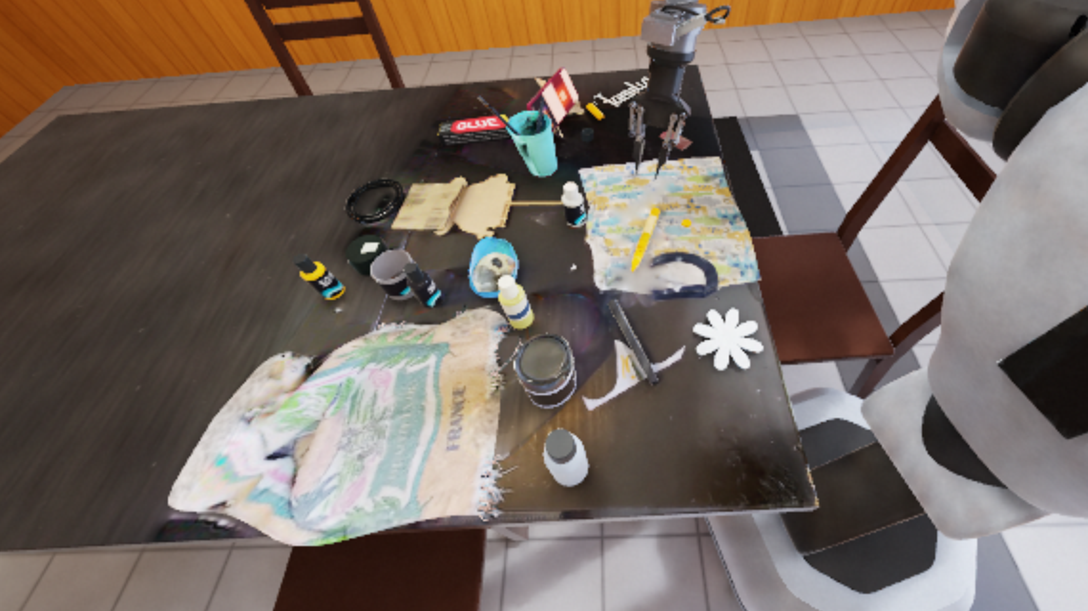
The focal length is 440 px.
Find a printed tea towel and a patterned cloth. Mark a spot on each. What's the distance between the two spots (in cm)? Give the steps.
Printed tea towel: pixel (279, 459), depth ≈ 55.7 cm
Patterned cloth: pixel (623, 191), depth ≈ 82.1 cm
Offset across the image ≈ 59.1 cm
Depth offset = 82.1 - 55.7 = 26.4 cm
Distance = √(offset across the image² + depth offset²) = √(59.1² + 26.4²) = 64.7 cm
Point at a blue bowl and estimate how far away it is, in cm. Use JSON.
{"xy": [493, 264], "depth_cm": 73.6}
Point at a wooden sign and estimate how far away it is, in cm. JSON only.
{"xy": [480, 216], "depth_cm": 80.4}
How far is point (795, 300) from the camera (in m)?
1.074
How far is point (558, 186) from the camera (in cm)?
84.6
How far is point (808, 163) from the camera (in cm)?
201.8
